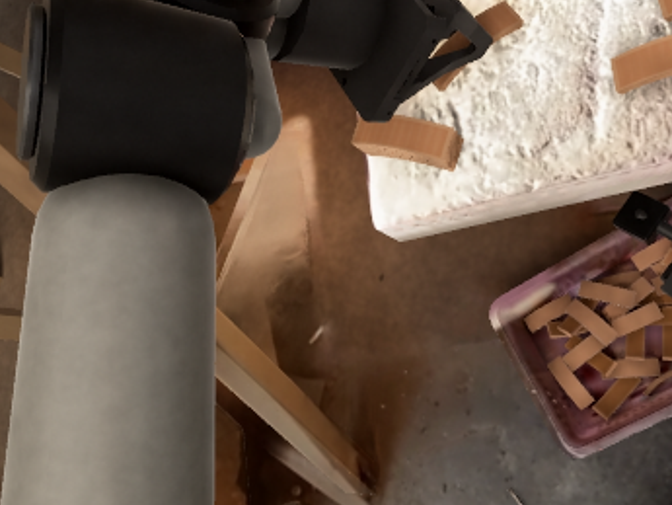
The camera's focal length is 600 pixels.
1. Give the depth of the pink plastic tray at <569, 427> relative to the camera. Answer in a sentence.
That's 71.3 cm.
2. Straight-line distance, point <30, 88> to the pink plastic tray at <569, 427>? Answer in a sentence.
The distance is about 70.4 cm.
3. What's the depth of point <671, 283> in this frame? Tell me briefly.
58.8 cm from the camera.
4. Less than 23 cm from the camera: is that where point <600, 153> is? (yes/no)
no
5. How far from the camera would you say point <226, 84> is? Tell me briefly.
Maybe 18.2 cm.
